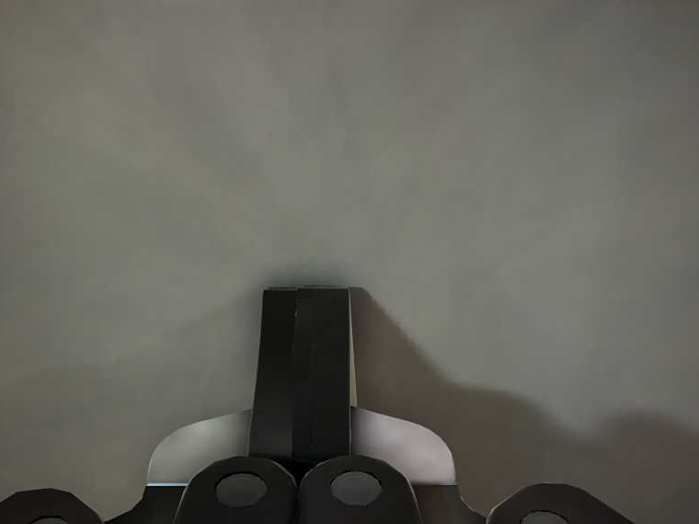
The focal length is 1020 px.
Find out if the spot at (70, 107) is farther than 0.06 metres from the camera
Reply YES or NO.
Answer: YES
